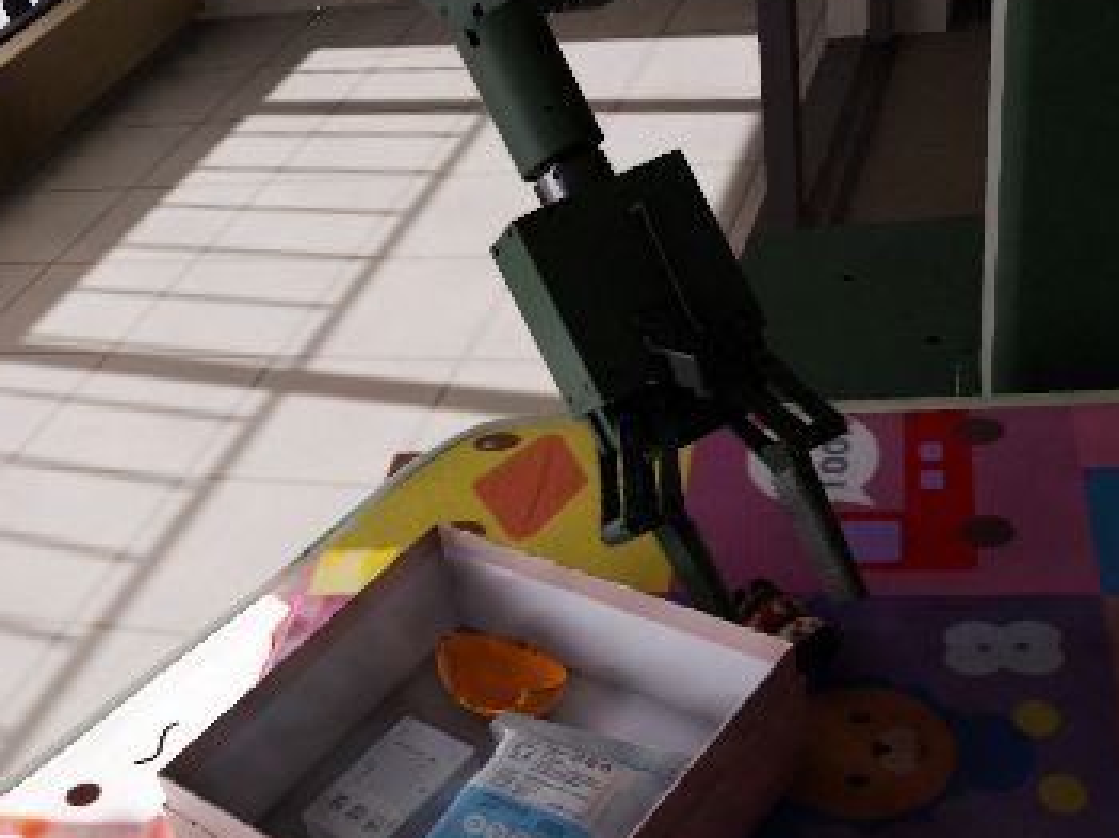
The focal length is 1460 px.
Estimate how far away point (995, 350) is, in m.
0.988
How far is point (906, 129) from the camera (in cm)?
222.6
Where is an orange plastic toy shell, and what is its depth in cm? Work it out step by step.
Pixel: (493, 666)
Endpoints: (438, 671), (565, 681)
Size in the image = √((565 − 438)² + (681 − 671)²) = 127 px
Actual size ≈ 6.2 cm
Distance from the camera = focal length × actual size / size in the image = 1460 × 6.2 / 127 = 71.3 cm
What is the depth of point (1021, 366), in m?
0.981
